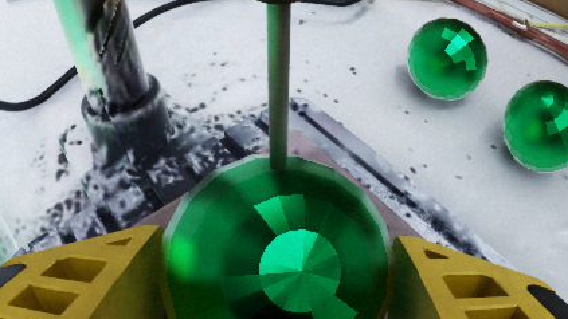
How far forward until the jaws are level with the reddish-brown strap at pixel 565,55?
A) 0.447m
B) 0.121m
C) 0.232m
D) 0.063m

C)

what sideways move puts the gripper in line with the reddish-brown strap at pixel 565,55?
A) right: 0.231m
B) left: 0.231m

A)

